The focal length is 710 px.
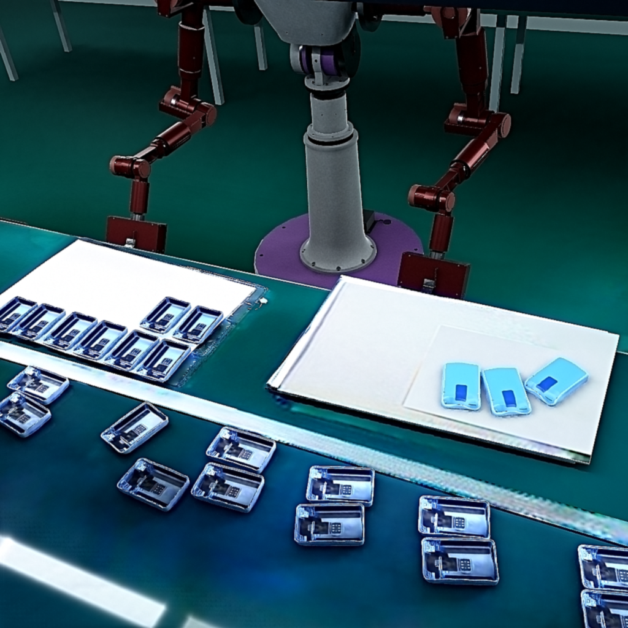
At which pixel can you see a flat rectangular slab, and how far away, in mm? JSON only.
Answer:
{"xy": [353, 335], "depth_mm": 1327}

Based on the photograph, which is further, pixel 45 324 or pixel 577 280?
pixel 577 280

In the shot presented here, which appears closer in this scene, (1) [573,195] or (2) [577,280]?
(2) [577,280]

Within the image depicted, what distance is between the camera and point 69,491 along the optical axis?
112.3 centimetres

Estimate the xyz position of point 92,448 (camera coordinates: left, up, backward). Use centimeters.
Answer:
(37.4, -22.6, -119.0)

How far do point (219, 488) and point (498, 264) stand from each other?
190.0 centimetres

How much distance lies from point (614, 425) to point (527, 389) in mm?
145

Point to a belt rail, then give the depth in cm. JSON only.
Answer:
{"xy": [482, 490], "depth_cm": 105.9}

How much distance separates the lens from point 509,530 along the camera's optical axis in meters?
1.011

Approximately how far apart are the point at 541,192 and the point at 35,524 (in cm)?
263.2

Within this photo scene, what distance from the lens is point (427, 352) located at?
1.277 metres

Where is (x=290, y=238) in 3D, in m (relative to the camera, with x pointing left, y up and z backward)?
(0.081, 0.260, -2.427)

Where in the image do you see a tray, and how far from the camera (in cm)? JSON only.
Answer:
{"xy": [225, 325], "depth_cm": 140.5}

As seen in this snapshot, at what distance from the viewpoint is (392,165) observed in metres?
3.415

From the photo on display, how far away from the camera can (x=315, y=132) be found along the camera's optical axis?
2.039 m

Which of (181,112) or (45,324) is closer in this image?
(45,324)

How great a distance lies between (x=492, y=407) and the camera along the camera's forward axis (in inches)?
45.21

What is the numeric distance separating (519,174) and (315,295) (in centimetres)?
211.5

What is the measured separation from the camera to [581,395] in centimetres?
117.0

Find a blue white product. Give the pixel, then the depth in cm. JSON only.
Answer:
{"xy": [130, 438], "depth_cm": 119.4}

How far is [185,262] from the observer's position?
1594 mm
